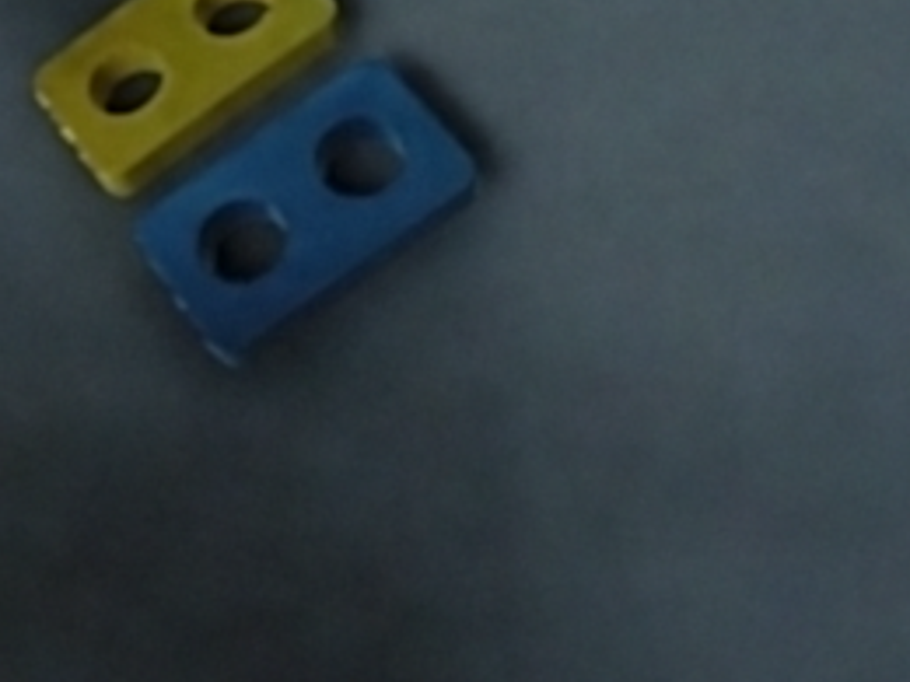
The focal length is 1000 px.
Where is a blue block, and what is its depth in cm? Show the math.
Position in the image: (344, 243)
Edges: (178, 302), (437, 115)
Size in pixels = sqrt((437 - 178)**2 + (302 - 115)**2) = 319 px
True size ~ 4.4 cm
Distance from the camera = focal length * true size / size in pixels = 1000 * 4.4 / 319 = 13.8 cm
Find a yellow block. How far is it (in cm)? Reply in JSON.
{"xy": [68, 82], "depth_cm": 14.5}
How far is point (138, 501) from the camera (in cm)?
13.8
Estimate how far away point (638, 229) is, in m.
0.139
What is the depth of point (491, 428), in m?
0.135
